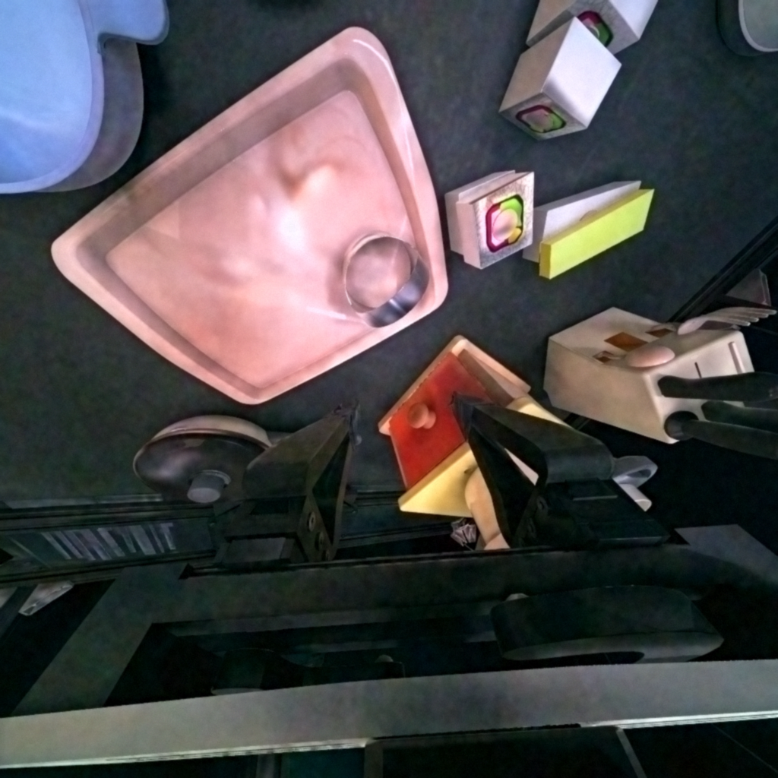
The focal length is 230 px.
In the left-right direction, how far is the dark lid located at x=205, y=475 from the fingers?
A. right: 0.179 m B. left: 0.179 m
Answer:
B
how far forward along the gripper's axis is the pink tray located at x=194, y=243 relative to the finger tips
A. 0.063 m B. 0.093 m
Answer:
A
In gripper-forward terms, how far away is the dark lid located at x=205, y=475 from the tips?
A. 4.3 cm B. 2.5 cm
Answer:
B
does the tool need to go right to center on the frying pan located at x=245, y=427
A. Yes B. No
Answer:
B
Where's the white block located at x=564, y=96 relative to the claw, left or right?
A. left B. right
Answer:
B
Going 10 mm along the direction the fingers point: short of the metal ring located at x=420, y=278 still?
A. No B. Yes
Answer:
B
